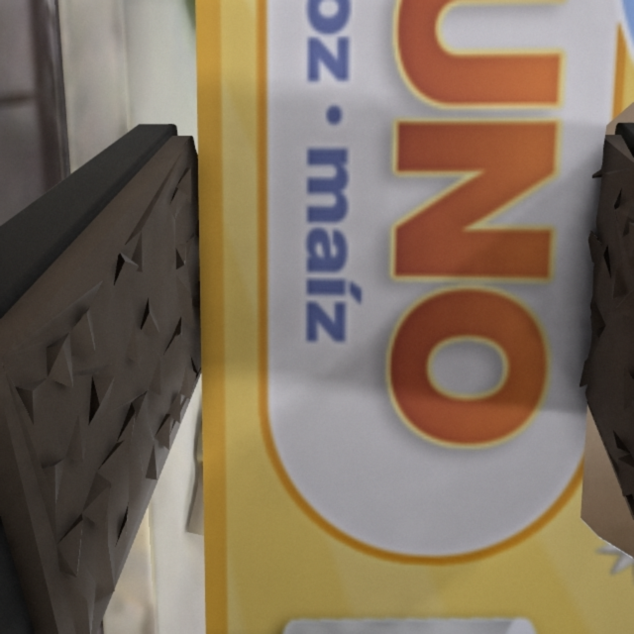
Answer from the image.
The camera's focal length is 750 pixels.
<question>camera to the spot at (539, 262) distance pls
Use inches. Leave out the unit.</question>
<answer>2.9</answer>
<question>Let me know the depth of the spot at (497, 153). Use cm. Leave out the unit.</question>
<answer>7.3</answer>
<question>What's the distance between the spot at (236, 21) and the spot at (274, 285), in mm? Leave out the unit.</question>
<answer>26</answer>
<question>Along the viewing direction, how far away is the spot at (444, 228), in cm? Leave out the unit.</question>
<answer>7.4</answer>
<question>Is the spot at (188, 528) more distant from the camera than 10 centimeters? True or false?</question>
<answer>true</answer>
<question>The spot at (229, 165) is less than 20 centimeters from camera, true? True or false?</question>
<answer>true</answer>
